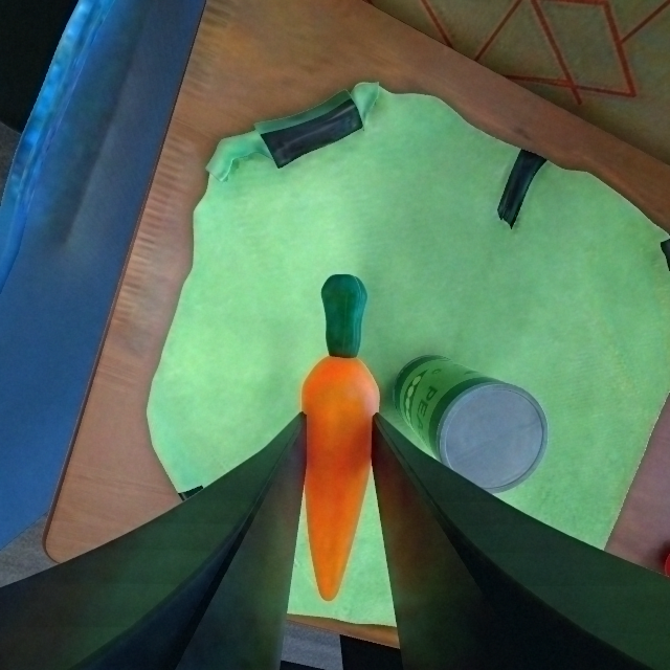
Seen from the wrist camera, the green can seen at x=451, y=396 is offset from the fingertips by 4 cm right.
